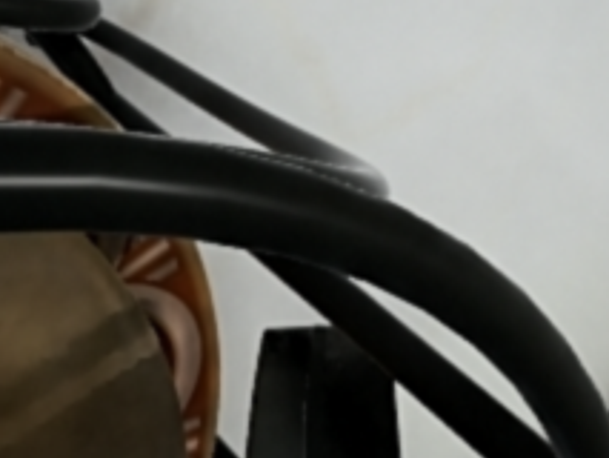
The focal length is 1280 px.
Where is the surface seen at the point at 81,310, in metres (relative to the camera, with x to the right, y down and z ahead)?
(-0.017, 0.006, 0.102)

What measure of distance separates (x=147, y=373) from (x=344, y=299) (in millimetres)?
21

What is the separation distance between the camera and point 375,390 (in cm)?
10.0

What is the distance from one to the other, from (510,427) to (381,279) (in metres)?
0.034

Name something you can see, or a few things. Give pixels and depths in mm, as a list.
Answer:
- wire coaster basket (295, 196): 49 mm

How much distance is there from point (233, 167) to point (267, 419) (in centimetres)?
5.5

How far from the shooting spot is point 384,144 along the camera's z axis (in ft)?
0.560

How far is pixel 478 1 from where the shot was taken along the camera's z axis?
0.169 m

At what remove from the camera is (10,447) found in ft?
0.340

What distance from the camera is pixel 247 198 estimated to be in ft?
0.155

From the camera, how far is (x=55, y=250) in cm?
9.8

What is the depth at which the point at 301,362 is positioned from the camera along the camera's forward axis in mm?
103

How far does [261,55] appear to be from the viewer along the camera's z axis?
151 millimetres

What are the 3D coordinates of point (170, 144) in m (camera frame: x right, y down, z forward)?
(-0.005, -0.003, 0.046)

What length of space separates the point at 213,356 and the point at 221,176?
82mm
